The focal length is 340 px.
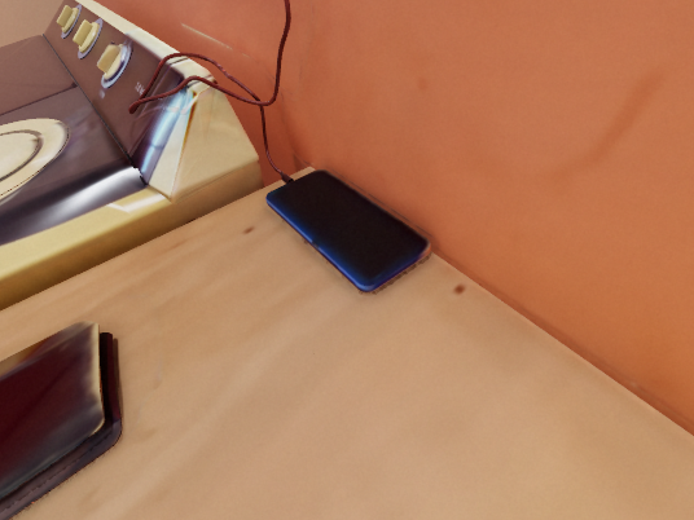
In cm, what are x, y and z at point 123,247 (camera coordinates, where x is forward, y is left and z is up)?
(33.2, 22.7, 1.1)

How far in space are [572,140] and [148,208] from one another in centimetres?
34.6

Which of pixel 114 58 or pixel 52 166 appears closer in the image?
pixel 52 166

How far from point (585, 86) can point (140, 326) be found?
0.31 m

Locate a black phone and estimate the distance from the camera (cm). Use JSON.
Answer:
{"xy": [377, 243], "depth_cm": 29.5}

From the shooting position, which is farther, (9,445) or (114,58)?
(114,58)

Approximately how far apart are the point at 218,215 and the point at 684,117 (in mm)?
335

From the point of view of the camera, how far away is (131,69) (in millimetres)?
399

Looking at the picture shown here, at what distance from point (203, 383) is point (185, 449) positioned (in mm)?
41

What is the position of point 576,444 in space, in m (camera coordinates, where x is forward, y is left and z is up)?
(0.192, -0.127, -0.104)

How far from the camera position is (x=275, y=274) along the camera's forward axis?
28.9cm

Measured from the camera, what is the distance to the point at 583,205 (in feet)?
0.63

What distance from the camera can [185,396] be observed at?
0.22 metres

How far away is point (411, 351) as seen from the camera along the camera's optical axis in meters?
0.23

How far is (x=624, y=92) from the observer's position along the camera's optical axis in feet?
0.51

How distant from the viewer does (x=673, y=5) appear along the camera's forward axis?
0.14 m

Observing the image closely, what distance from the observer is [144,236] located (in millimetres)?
340

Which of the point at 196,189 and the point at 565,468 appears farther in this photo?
the point at 196,189
